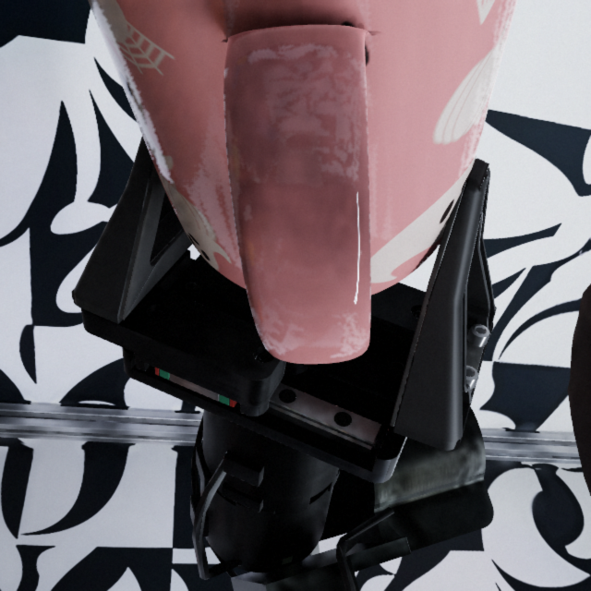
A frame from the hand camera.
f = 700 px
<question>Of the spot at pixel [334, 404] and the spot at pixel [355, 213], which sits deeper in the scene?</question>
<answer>The spot at pixel [334, 404].</answer>
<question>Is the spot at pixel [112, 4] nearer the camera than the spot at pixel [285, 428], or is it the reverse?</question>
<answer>The spot at pixel [112, 4].</answer>
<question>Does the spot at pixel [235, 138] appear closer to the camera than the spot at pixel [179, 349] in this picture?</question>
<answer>Yep.</answer>
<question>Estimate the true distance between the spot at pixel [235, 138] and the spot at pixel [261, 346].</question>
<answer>Roughly 147 mm.</answer>
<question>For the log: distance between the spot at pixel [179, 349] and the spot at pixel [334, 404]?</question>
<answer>Roughly 57 mm.</answer>
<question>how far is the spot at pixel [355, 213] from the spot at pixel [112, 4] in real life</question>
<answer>Roughly 61 mm.</answer>
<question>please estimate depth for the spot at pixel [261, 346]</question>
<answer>Roughly 228 mm.</answer>
